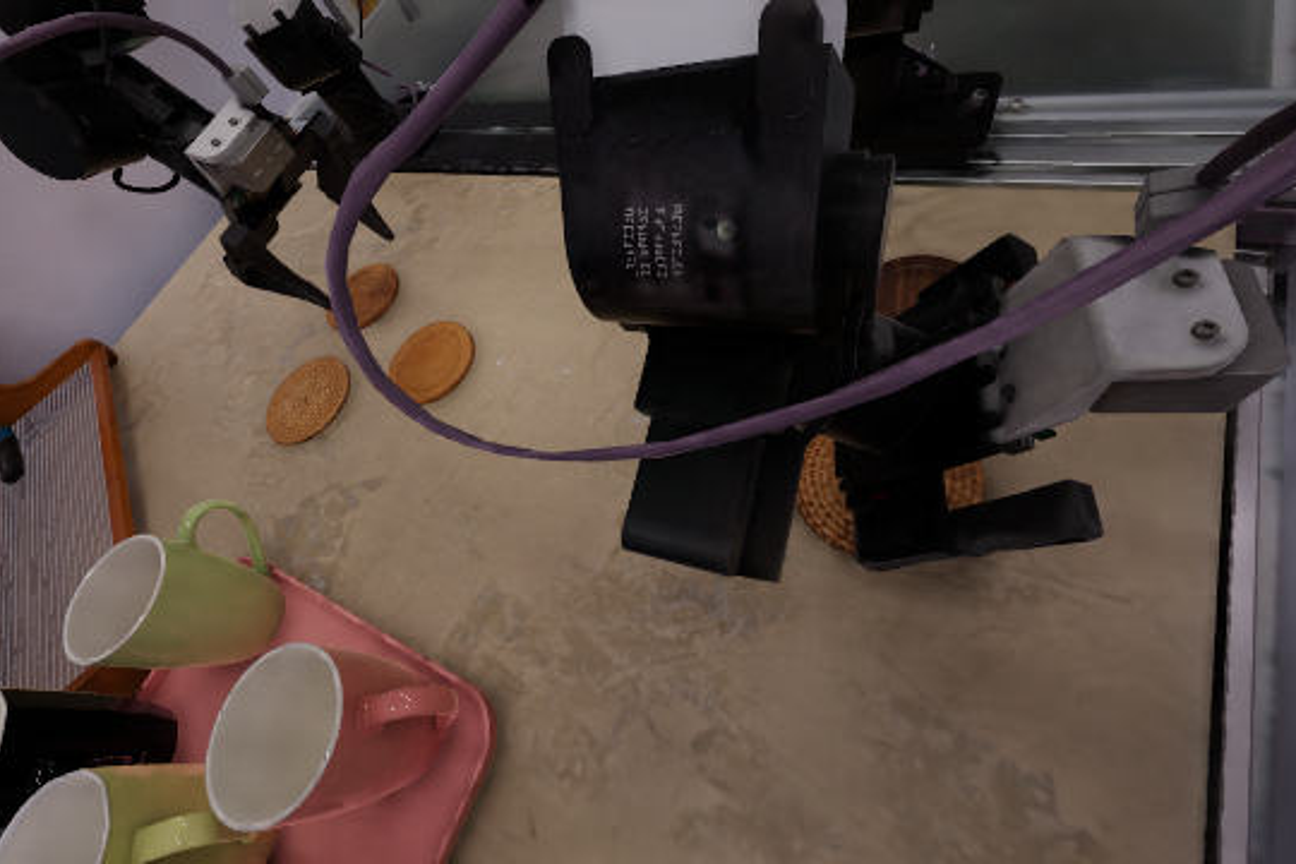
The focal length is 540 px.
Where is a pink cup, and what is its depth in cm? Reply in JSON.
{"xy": [315, 699], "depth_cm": 33.0}
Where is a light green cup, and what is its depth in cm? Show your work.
Position in the image: (186, 625)
Endpoints: (138, 535), (192, 666)
Size in pixels = √((192 − 138)² + (666 − 535)²) = 142 px
Real size ≈ 9.7 cm
Distance = focal length × real size / size in pixels = 540 × 9.7 / 142 = 36.9 cm
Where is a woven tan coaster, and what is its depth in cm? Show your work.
Position in the image: (296, 423)
Endpoints: (271, 437), (344, 364)
Size in pixels = √((344 − 271)² + (437 − 364)²) = 103 px
Real size ≈ 9.8 cm
Distance = focal length × real size / size in pixels = 540 × 9.8 / 103 = 51.4 cm
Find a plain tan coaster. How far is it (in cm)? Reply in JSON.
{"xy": [442, 358], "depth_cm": 50.4}
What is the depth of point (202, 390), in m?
0.62
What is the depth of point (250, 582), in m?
0.41
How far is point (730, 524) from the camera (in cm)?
16.3
